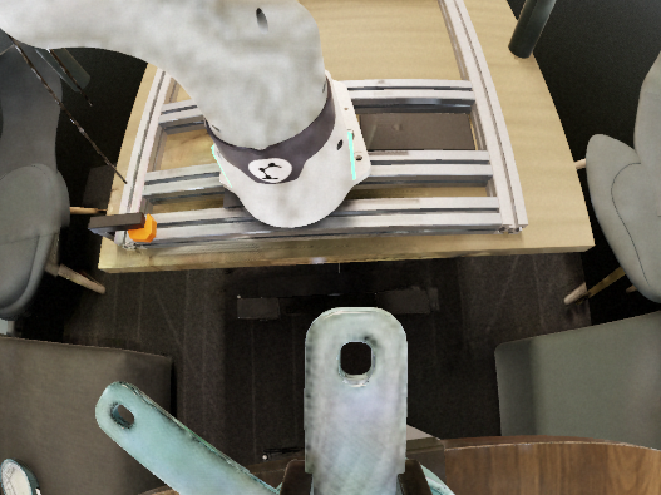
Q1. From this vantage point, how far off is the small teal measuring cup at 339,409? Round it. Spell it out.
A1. seven centimetres

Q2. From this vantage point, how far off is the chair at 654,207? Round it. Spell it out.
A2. eighty-two centimetres

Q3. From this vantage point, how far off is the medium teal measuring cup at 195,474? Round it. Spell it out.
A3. ten centimetres

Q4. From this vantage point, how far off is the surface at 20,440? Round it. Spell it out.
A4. seventy-seven centimetres

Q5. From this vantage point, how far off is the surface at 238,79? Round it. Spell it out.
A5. twenty-one centimetres

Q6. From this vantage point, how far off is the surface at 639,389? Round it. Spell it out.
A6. seventy-four centimetres

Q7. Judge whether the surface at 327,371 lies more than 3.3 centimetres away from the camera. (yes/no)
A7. yes

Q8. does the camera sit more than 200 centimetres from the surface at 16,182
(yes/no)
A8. no

